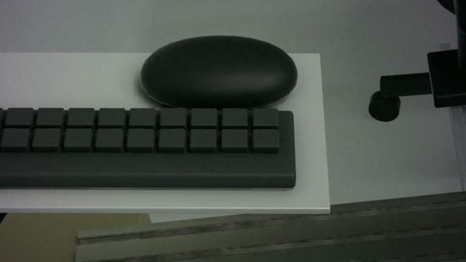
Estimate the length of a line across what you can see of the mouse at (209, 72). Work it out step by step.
Physical size ≈ 10.1 cm
Edges: (140, 72), (297, 72)
Size in pixels = 297 - 140 = 157 px
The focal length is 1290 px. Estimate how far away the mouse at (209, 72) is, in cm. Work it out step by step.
Depth = focal length · physical size / size in pixels = 1290 · 10.1 / 157 = 83.0 cm
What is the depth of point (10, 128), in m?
0.789
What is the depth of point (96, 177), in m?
0.770
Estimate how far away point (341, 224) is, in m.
1.146
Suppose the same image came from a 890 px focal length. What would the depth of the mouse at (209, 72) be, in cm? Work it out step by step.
Depth = focal length · physical size / size in pixels = 890 · 10.1 / 157 = 57.3 cm
